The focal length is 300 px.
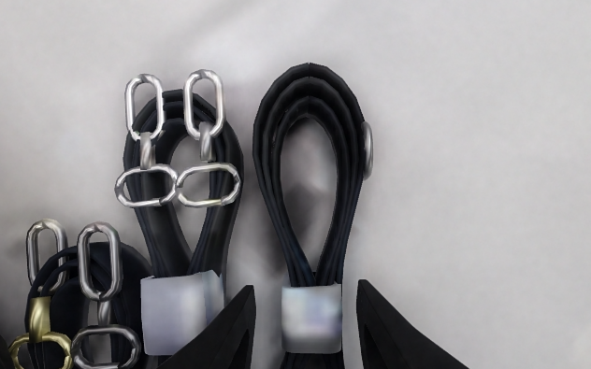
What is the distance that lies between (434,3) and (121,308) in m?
0.18

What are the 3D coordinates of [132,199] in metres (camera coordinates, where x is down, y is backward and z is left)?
(0.006, -0.118, 0.064)

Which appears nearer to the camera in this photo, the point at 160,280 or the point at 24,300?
the point at 160,280

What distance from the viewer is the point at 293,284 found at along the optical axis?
4.24 inches

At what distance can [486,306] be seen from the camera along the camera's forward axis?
0.13 m

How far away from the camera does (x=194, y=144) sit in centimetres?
13.8

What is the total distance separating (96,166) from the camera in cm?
13.8

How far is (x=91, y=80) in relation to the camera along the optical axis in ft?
0.46

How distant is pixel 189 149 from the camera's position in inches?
5.41

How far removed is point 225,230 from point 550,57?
162 mm

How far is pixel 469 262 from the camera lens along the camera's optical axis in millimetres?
130

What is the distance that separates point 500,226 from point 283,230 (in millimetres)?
98

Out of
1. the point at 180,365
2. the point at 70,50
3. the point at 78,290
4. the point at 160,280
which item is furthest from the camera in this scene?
the point at 70,50

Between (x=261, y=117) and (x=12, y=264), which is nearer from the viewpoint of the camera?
(x=261, y=117)

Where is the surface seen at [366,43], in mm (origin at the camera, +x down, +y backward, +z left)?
(-64, -138, -32)

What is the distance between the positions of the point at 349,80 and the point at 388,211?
62 mm

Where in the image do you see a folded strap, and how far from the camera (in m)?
(338,113), 0.119 m

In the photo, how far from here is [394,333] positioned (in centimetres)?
6.9
